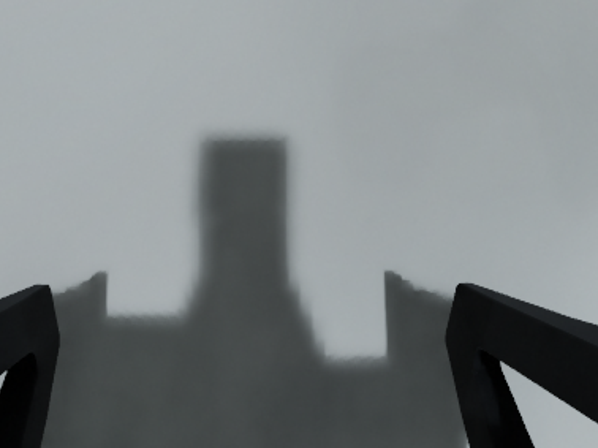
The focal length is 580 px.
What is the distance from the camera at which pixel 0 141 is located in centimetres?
16.8

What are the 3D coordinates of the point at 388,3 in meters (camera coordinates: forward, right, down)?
(0.194, 0.033, -0.077)

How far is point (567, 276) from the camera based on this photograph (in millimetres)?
180

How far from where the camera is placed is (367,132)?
18.2 centimetres

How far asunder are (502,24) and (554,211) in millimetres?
70

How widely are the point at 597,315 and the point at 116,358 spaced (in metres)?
0.15

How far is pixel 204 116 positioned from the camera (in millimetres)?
177

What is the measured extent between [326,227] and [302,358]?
39mm

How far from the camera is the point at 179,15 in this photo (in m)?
0.18

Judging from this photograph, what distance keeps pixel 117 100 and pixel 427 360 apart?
0.408 feet

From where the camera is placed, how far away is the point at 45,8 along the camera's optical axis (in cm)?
18.0

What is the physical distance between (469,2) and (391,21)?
0.109ft

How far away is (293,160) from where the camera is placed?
17.7cm

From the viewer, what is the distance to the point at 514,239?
180 mm

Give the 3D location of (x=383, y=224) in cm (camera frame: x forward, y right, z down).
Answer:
(17.6, 2.6, 0.0)

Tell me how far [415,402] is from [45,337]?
0.11 meters

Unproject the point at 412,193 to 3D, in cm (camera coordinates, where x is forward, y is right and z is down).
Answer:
(17.9, 3.5, -0.9)

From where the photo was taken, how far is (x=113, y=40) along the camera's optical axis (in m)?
0.18
